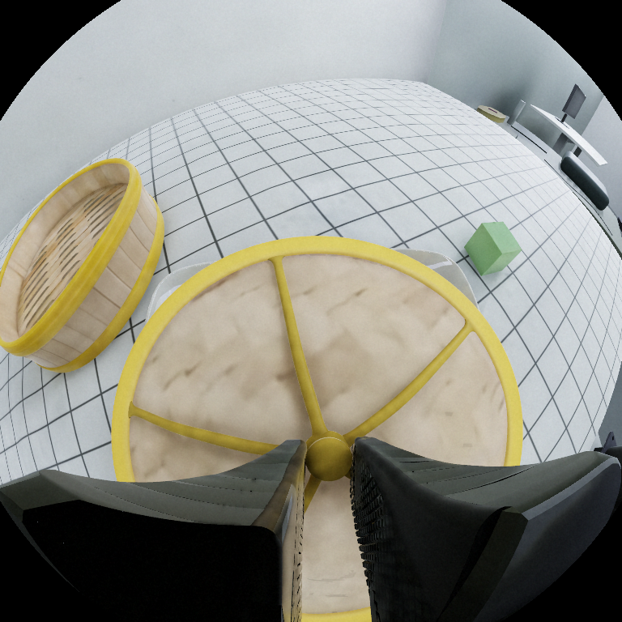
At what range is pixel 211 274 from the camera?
12.6 centimetres

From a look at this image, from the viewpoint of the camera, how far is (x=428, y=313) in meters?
0.115

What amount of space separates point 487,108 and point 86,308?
1998 millimetres

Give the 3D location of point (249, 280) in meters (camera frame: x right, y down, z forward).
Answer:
(-0.031, -0.015, 0.124)

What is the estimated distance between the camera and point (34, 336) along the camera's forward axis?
0.317 feet

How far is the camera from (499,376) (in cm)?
10.3

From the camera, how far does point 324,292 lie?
115 mm

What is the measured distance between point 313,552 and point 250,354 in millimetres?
85

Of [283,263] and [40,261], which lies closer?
[283,263]

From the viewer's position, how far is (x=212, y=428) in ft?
0.278

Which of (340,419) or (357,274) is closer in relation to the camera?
(340,419)

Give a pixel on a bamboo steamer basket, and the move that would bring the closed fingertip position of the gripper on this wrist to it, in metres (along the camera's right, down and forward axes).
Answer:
[74,238], offset (-0.259, -0.127, 0.107)

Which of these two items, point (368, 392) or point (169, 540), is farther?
point (368, 392)

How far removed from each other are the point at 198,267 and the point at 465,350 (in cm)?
16.9

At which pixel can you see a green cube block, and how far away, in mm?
(496, 242), 162 mm

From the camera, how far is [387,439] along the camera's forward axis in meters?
0.080

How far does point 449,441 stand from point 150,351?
0.479ft

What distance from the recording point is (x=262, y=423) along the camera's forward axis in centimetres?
8.3

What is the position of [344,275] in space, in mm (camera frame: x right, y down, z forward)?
(17, -17, 123)
